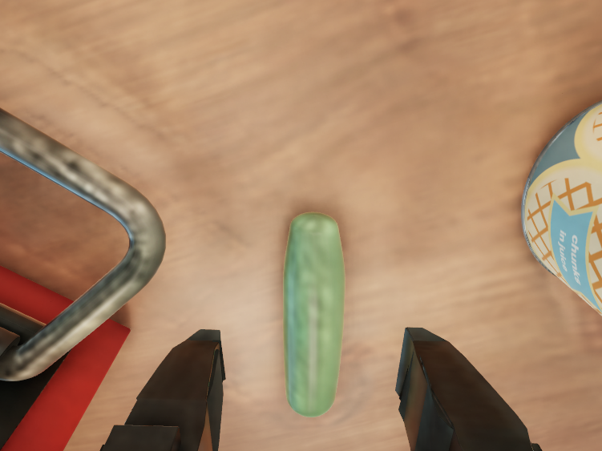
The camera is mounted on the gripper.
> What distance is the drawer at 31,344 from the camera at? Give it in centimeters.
11.4 cm, roughly.
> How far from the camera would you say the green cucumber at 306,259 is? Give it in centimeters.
That's 13.3 cm.
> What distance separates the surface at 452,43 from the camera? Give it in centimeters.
Depth: 12.9 cm.
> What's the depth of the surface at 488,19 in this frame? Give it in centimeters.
It's about 12.6 cm away.
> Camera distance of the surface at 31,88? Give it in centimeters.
I'd estimate 13.2 cm.
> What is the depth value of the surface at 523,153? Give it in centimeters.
It's 14.0 cm away.
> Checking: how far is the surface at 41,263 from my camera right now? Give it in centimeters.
The surface at 41,263 sits about 15.2 cm away.
